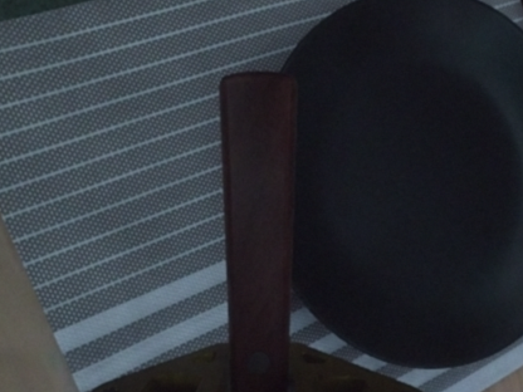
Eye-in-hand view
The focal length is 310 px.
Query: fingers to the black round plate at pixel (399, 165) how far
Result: about 14.7 cm
